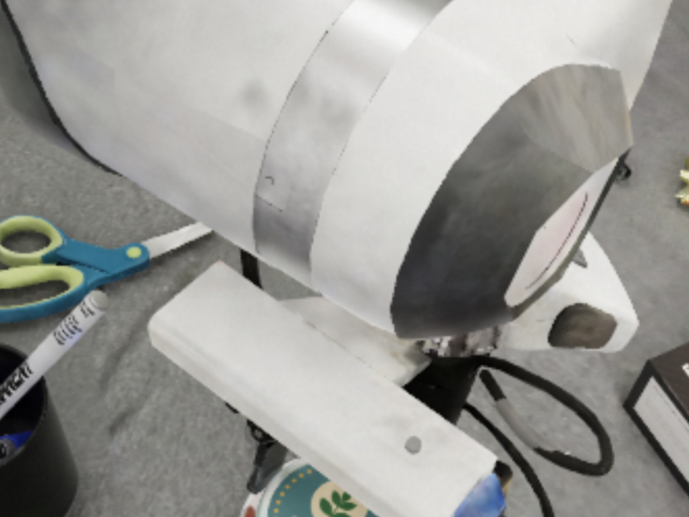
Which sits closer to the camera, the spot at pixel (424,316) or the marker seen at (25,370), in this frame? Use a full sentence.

Comparing the spot at pixel (424,316) and the marker seen at (25,370), the smaller distance from the camera belongs to the spot at pixel (424,316).

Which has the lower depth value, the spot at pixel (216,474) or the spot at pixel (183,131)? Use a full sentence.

Out of the spot at pixel (216,474) and the spot at pixel (183,131), closest to the camera is the spot at pixel (183,131).

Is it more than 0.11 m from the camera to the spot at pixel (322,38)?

Yes.

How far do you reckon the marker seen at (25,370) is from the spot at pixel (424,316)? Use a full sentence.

A string stretched from the marker seen at (25,370) to the spot at pixel (424,316) would measure 0.299 m.

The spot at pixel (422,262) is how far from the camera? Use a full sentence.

Relative to the camera, the spot at pixel (422,262) sits at a depth of 0.236 m.

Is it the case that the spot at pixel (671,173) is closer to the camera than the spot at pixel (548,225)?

No.

